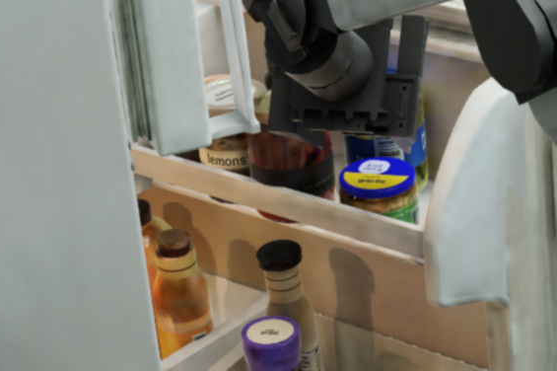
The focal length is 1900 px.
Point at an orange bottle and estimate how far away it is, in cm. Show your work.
Pixel: (172, 280)
Edges: (171, 228), (188, 343)
Size in the image = √((188 - 171)² + (343 - 228)²) = 116 px
Actual size ≈ 11.3 cm
Depth = focal length × actual size / size in the image = 1900 × 11.3 / 116 = 185.1 cm
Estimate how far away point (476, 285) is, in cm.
157.1
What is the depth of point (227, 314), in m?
1.965
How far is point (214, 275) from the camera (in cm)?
195.5
